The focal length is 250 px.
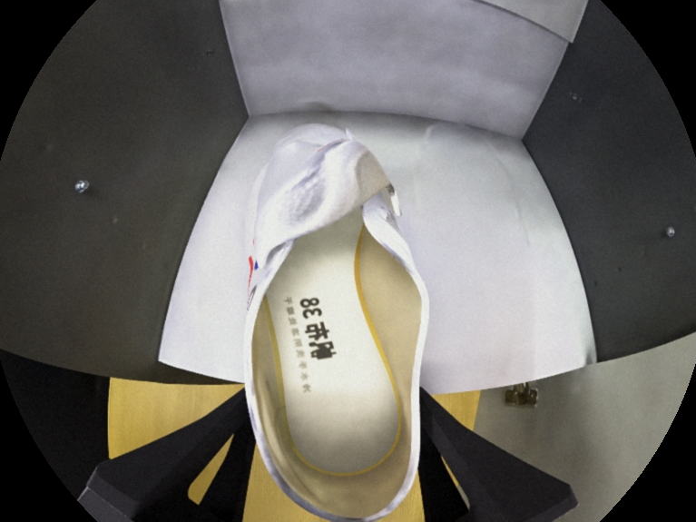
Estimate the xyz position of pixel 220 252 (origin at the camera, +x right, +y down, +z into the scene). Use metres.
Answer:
(-0.100, -0.006, 0.178)

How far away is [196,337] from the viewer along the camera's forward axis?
0.148 metres

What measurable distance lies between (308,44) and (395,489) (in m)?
0.331

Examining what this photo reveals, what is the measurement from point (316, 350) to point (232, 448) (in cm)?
6.5

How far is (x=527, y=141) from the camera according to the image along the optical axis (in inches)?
9.73

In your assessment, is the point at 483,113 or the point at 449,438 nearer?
the point at 449,438

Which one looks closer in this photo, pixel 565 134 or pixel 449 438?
pixel 449 438

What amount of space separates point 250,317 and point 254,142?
0.227 meters

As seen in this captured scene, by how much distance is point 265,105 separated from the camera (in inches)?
9.98

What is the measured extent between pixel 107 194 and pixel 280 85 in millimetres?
221

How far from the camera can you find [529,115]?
0.223 meters

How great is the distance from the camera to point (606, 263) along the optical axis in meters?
0.136

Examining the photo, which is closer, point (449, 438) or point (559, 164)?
point (449, 438)

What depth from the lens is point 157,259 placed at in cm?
14.6

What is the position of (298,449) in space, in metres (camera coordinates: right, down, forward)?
(-0.024, 0.092, 0.096)

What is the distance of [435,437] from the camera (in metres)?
0.064

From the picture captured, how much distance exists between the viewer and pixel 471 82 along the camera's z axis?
206mm
